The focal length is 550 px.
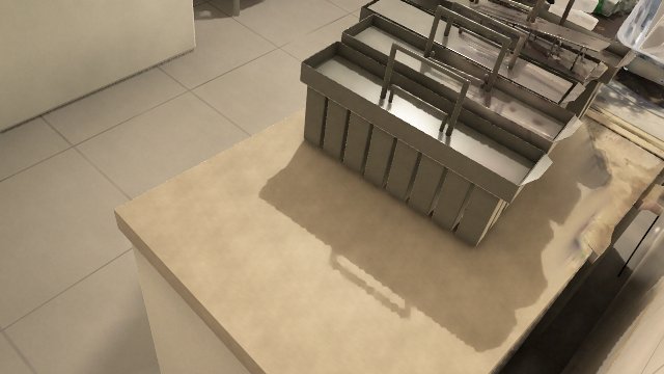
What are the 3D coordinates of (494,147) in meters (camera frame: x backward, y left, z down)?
(-0.927, -0.271, -0.067)

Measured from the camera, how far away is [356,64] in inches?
41.25

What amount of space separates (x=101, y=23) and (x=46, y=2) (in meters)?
0.261

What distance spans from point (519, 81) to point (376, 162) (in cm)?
29.7

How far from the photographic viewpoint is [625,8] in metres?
1.710

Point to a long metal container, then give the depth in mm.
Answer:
(526, 75), 1022 mm

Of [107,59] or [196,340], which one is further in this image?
[107,59]

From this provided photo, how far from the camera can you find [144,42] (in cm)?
261.1

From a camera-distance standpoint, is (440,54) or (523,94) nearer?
(523,94)

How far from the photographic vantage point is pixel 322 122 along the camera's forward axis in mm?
1046

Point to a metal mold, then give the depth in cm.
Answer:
(570, 95), 98.9 cm

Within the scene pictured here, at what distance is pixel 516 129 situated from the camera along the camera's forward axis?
918mm

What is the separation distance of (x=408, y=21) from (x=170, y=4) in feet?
6.011

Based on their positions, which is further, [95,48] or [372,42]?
[95,48]

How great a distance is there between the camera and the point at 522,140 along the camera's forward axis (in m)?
0.909

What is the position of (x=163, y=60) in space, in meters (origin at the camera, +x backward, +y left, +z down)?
(-2.764, 0.840, -0.628)

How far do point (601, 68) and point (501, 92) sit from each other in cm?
24.2

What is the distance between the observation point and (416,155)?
93.5 cm

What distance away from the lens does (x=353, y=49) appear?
1.033 m
